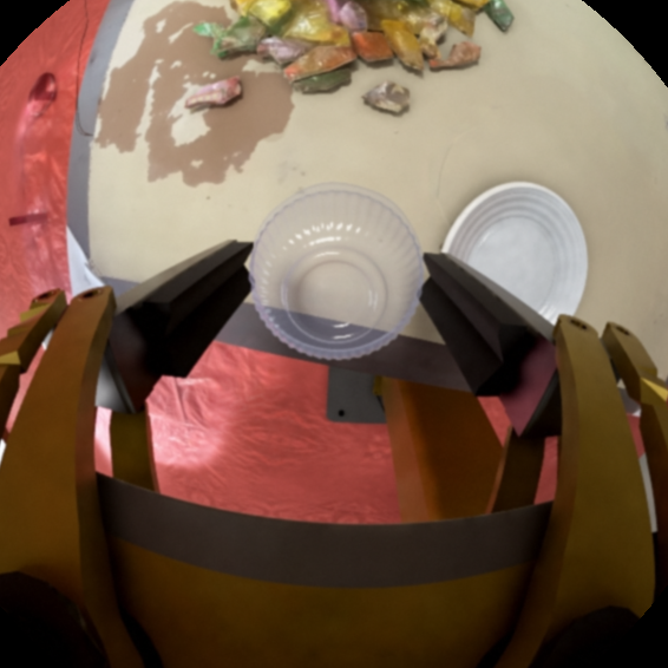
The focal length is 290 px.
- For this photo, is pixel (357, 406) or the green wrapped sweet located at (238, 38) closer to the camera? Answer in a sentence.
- From the camera's viewpoint, the closer of pixel (357, 406) and the green wrapped sweet located at (238, 38) is the green wrapped sweet located at (238, 38).
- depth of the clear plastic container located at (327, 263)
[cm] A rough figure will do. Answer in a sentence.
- The clear plastic container located at (327, 263) lies at roughly 10 cm from the camera.
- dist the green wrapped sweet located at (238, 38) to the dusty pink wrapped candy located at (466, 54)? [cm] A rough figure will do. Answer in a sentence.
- The direct distance between the green wrapped sweet located at (238, 38) and the dusty pink wrapped candy located at (466, 54) works out to 13 cm.
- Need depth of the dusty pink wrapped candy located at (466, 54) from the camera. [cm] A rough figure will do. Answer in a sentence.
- The distance from the camera to the dusty pink wrapped candy located at (466, 54) is 10 cm.
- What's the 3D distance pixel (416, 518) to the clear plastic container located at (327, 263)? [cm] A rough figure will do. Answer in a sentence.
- The straight-line distance between pixel (416, 518) and the clear plastic container located at (327, 263) is 41 cm.
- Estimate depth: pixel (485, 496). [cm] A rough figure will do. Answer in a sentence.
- The estimated depth of pixel (485, 496) from the camera is 32 cm.
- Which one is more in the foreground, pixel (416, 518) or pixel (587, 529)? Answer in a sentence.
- Between pixel (587, 529) and pixel (416, 518), the nearer to the camera turns out to be pixel (587, 529).
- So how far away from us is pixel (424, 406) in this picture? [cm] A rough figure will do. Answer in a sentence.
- Pixel (424, 406) is at a depth of 49 cm.
